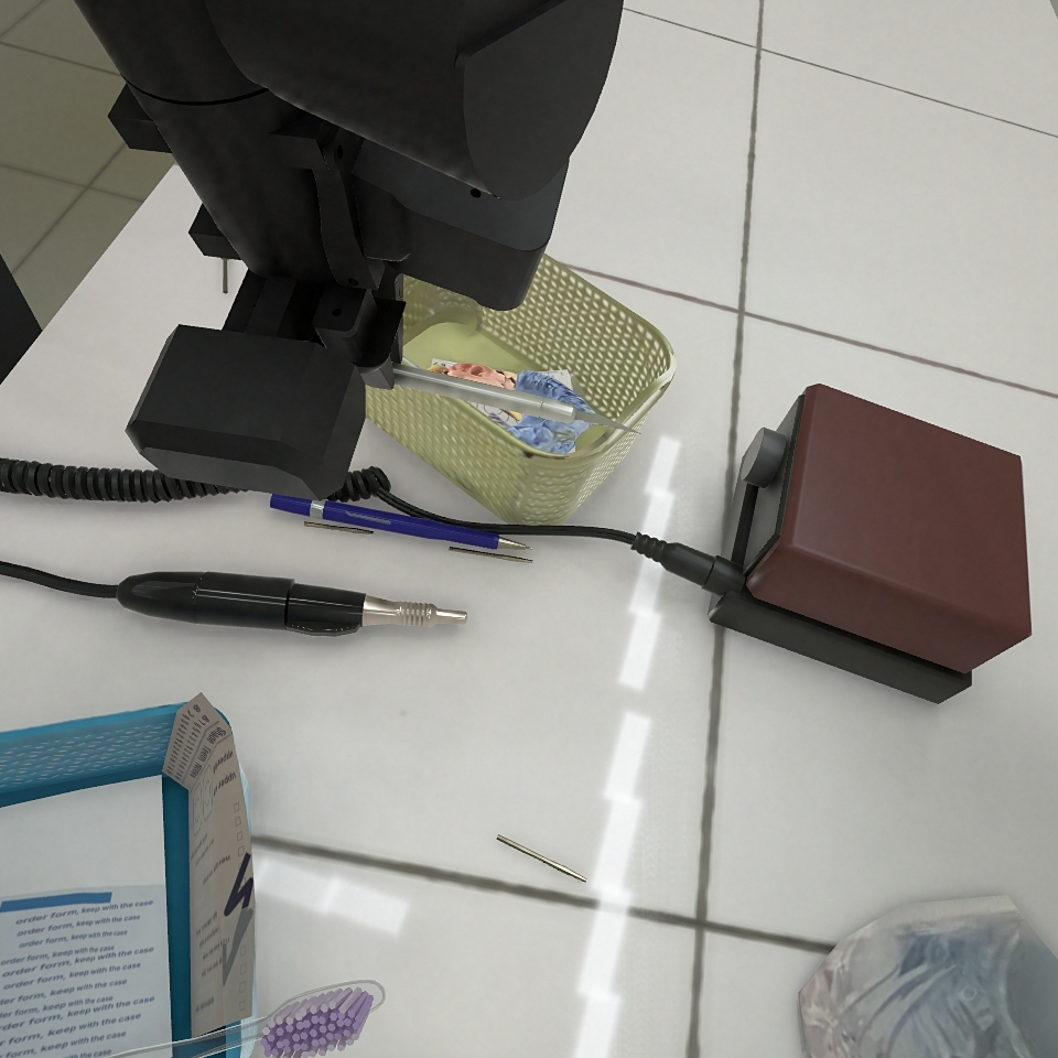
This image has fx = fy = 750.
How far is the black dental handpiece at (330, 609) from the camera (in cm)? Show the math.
Actual size ≈ 17.1 cm
Opposite edges: (116, 589), (465, 622)
Size in the image = sqrt((465 - 116)^2 + (622 - 589)^2) = 351 px
Depth = focal length * actual size / size in the image = 750 * 17.1 / 351 = 36.5 cm
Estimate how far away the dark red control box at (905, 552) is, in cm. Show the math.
Actual size ≈ 16.8 cm
Opposite edges: (735, 491), (1030, 598)
Size in the image = sqrt((1030 - 735)^2 + (598 - 491)^2) = 314 px
Depth = focal length * actual size / size in the image = 750 * 16.8 / 314 = 40.1 cm
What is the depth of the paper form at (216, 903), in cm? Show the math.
Actual size ≈ 11.4 cm
Opposite edges: (194, 697), (230, 1023)
Size in the image = sqrt((230 - 194)^2 + (1023 - 697)^2) = 328 px
Depth = focal length * actual size / size in the image = 750 * 11.4 / 328 = 26.1 cm
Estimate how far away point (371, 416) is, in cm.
46.9
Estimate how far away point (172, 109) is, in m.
0.18
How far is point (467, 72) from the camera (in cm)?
12.6
